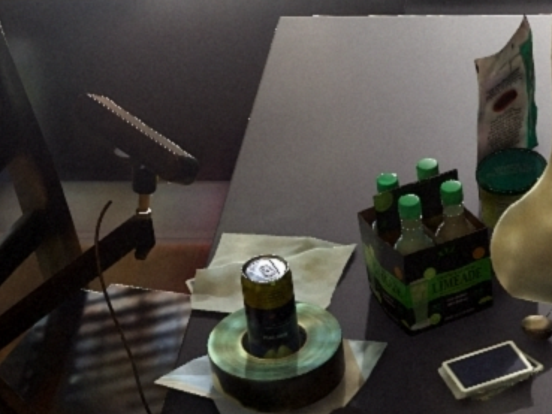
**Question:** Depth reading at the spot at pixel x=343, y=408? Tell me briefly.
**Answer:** Somewhere near 3.60 m.

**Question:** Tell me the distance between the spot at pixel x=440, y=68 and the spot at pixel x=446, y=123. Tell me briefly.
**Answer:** My estimate is 0.13 m.

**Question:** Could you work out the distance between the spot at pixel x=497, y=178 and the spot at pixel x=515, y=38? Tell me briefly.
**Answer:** Best guess: 0.17 m.

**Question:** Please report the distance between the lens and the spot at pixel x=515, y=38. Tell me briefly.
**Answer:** It's about 4.79 m away.

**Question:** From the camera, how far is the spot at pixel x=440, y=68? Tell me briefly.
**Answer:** Maybe 5.12 m.

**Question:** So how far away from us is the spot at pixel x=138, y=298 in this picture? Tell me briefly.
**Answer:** 5.27 m, roughly.

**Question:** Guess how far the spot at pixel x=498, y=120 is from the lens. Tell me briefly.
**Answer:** About 4.82 m from the camera.

